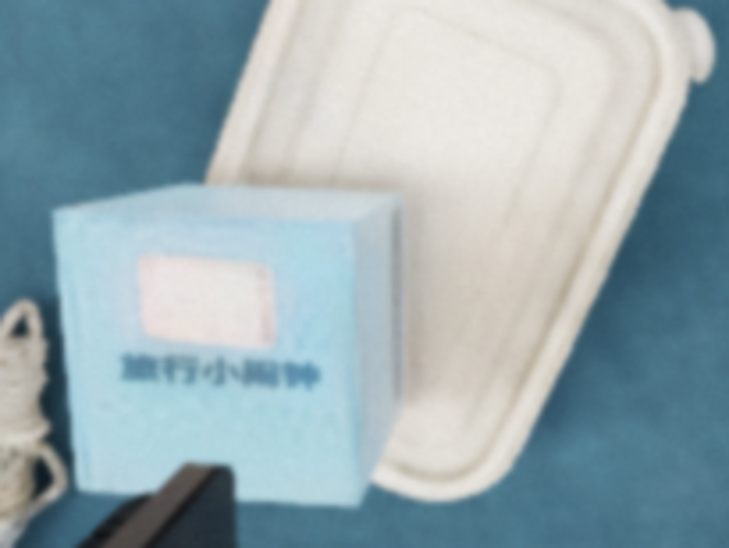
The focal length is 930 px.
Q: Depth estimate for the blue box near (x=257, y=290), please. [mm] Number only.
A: 223
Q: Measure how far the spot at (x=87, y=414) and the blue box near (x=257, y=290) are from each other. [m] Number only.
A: 0.054
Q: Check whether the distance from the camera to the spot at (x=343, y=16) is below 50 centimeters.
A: Yes
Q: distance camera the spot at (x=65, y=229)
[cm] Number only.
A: 23.0
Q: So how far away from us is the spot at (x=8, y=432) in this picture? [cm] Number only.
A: 38.1
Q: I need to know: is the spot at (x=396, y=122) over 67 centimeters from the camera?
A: No
